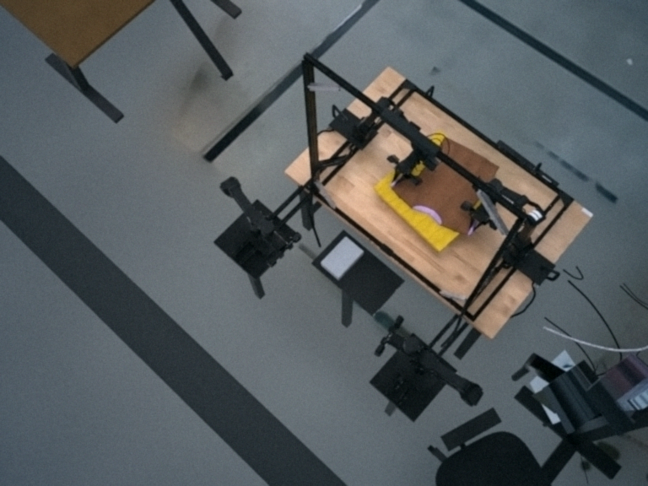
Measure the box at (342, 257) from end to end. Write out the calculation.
Actual span ~ 17.4 cm
Opposite edges: (329, 271), (355, 244)
Apparent span = sqrt((355 - 329)**2 + (271 - 244)**2) = 37 px
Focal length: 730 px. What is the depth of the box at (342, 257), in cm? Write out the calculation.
Depth = focal length * actual span / apparent span = 730 * 17.4 / 37 = 343.3 cm
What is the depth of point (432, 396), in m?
3.070
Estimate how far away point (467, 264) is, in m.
3.272
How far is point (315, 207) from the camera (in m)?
3.996
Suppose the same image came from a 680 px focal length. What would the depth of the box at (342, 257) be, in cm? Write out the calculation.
Depth = focal length * actual span / apparent span = 680 * 17.4 / 37 = 319.8 cm
